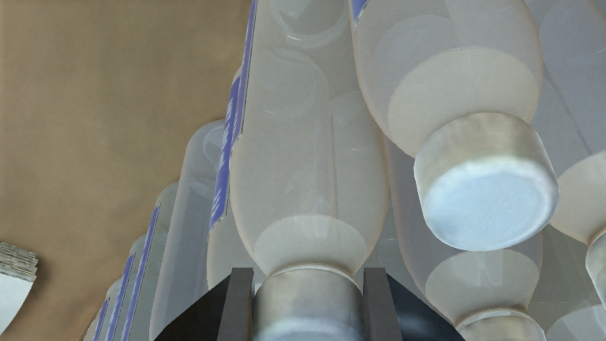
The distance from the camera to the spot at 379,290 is 0.16m.
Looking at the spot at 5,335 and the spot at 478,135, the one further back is the spot at 5,335.
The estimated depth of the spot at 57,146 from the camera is 0.40m.
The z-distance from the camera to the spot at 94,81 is 0.36m.
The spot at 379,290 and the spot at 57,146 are 0.30m apart.
